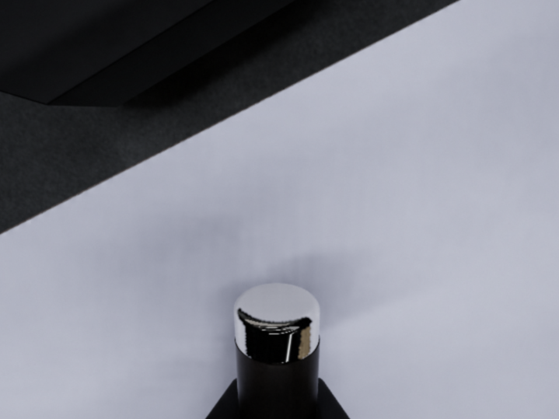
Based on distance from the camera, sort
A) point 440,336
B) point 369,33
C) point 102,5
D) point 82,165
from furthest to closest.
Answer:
point 82,165 → point 369,33 → point 102,5 → point 440,336

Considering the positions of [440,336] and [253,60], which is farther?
[253,60]

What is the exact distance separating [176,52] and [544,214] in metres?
0.555

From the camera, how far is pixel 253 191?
0.348 feet

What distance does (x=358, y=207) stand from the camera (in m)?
0.108

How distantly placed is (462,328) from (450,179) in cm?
5.3

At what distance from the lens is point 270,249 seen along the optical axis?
0.112m

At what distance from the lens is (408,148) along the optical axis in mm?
103

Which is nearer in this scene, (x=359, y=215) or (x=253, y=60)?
(x=359, y=215)

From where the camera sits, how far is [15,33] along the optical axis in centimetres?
44.4

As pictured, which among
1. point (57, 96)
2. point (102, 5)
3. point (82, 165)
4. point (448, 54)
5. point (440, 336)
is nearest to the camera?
point (448, 54)

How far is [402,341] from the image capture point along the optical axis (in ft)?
0.400

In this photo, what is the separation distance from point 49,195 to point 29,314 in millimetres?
761

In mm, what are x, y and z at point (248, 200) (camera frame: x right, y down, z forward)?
(-9, -3, 107)

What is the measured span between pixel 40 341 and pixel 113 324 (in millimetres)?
27

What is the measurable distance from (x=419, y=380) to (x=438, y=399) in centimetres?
1.1

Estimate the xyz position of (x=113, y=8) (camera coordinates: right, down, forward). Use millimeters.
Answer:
(-205, -249, 437)

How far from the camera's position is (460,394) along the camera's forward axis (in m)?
0.128

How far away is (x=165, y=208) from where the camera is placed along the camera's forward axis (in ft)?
0.353

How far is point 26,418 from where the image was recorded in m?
0.130

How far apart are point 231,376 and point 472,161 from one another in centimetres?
10.7

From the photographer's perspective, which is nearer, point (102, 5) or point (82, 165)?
point (102, 5)

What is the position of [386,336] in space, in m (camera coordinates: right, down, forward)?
(0.037, 0.044, 0.121)
